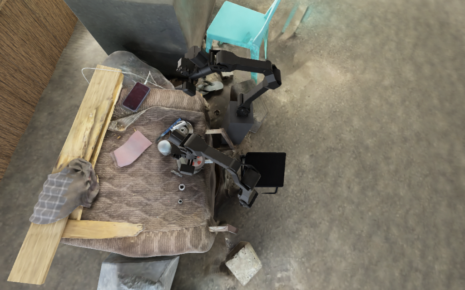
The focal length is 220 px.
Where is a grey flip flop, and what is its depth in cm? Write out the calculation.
Location: (205, 89)
Opposite edges: (196, 85), (222, 89)
Size in pixels = √((222 - 196)² + (89 - 85)²) = 26 px
True size ≈ 21.6 cm
Depth = focal length · true size / size in pixels = 220 · 21.6 / 26 = 182.8 cm
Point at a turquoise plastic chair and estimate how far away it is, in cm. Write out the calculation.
Location: (251, 34)
Opposite edges: (212, 21), (268, 29)
Size in pixels = √((268 - 212)² + (29 - 21)²) = 57 px
True size ≈ 41.4 cm
Depth = focal length · true size / size in pixels = 220 · 41.4 / 57 = 159.8 cm
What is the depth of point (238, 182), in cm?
78.6
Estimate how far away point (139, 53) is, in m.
1.613
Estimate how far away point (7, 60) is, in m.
1.416
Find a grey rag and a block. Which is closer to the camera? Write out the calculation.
Grey rag: at (76, 186), depth ≈ 94.9 cm
Block: at (246, 267), depth ≈ 129.0 cm
Compare the depths: 94.9 < 129.0
Closer to the camera: grey rag
